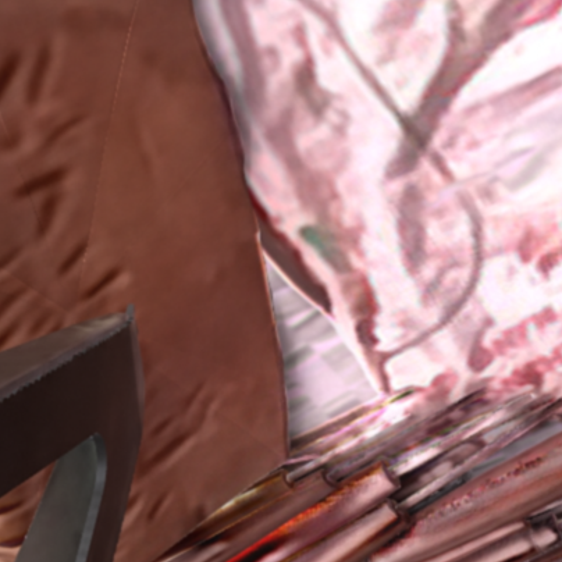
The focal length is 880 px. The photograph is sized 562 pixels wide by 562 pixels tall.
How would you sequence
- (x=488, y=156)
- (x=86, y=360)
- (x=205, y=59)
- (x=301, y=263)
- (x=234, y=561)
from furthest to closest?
(x=234, y=561), (x=301, y=263), (x=488, y=156), (x=205, y=59), (x=86, y=360)

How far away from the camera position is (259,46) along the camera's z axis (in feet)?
0.749

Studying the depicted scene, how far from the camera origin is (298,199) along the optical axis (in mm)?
257

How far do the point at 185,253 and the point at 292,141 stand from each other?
4.4 cm

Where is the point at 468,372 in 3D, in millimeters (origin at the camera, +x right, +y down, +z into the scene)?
(65, 32, 307)

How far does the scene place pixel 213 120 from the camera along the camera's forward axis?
0.231 metres

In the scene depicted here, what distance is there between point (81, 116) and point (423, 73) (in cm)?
9.0

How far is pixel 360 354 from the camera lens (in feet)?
0.996

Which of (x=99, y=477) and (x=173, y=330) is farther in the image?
(x=173, y=330)

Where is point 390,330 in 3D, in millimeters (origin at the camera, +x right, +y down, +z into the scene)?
(37, 17, 295)

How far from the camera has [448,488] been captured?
0.344 meters

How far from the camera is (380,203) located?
25.9 cm

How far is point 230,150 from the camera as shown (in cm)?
24.0

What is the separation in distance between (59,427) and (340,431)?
24.8 centimetres

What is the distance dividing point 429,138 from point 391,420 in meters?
0.116

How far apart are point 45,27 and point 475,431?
0.208m

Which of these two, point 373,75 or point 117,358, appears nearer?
point 117,358

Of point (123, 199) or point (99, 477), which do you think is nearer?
point (99, 477)

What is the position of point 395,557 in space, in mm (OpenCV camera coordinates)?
(45, 108, 352)

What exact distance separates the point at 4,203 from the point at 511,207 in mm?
143

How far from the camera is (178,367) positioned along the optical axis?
269 mm

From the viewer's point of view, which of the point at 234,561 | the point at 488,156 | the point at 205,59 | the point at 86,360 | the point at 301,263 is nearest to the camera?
the point at 86,360

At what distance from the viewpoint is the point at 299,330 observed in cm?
29.4
